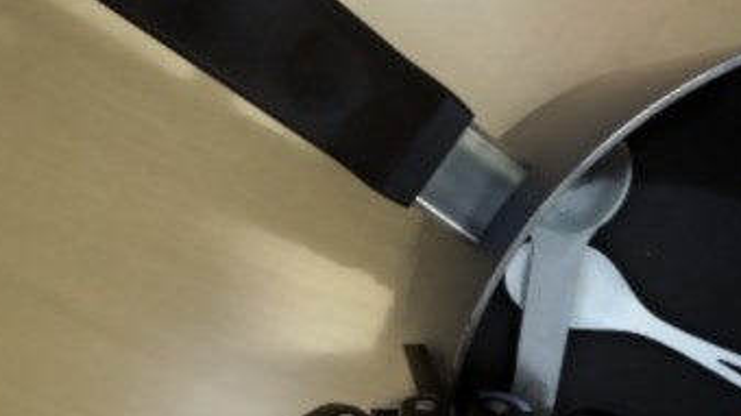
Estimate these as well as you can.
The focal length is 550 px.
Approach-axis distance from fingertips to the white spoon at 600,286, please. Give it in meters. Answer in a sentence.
The along-axis distance from the fingertips to the white spoon at 600,286 works out to 0.051 meters.
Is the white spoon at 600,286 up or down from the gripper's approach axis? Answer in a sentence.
In the tool frame, the vertical direction toward the white spoon at 600,286 is up.
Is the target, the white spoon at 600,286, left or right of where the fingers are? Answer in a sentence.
From the hand's current position, the white spoon at 600,286 is to the right.
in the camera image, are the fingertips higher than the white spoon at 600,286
No.
